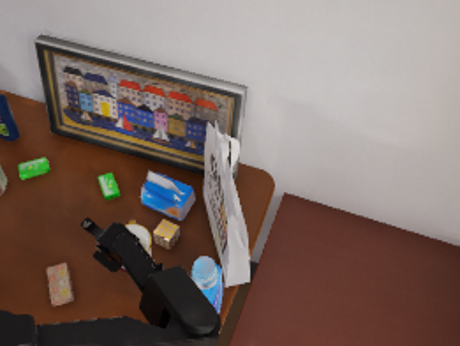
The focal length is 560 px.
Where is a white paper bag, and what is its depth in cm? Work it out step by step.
Location: (233, 262)
Edges: (217, 125), (232, 285)
Size in the image = √((232 - 217)² + (285 - 125)²) = 161 px
Actual size ≈ 43.6 cm
Depth = focal length × actual size / size in the image = 560 × 43.6 / 161 = 151.7 cm
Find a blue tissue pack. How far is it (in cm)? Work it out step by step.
Location: (161, 195)
Edges: (142, 184), (191, 206)
Size in the image = √((191 - 142)² + (206 - 184)²) = 54 px
Actual size ≈ 15.5 cm
Depth = focal length × actual size / size in the image = 560 × 15.5 / 54 = 160.7 cm
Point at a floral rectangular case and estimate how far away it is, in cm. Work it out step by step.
Location: (59, 276)
Edges: (56, 265), (63, 303)
Size in the image = √((63 - 56)² + (303 - 265)²) = 39 px
Actual size ≈ 10.7 cm
Depth = focal length × actual size / size in the image = 560 × 10.7 / 39 = 153.6 cm
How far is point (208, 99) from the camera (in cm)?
156.2
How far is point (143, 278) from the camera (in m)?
1.156
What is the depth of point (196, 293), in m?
1.111
